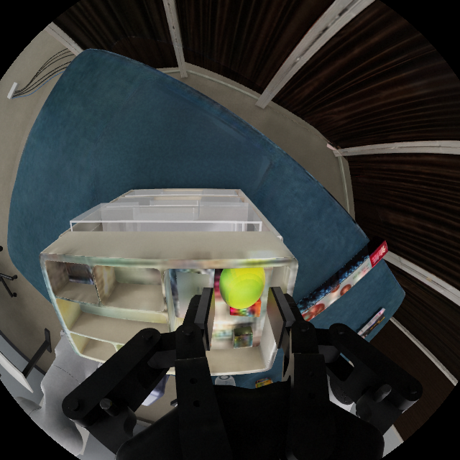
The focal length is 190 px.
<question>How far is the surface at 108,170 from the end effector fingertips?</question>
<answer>0.351 meters</answer>
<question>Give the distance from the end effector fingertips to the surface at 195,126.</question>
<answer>0.309 meters</answer>
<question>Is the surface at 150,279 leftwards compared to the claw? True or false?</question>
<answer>true</answer>
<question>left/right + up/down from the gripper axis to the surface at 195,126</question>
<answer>left: 0.071 meters; up: 0.179 meters</answer>
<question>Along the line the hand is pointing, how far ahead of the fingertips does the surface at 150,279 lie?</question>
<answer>0.028 meters</answer>
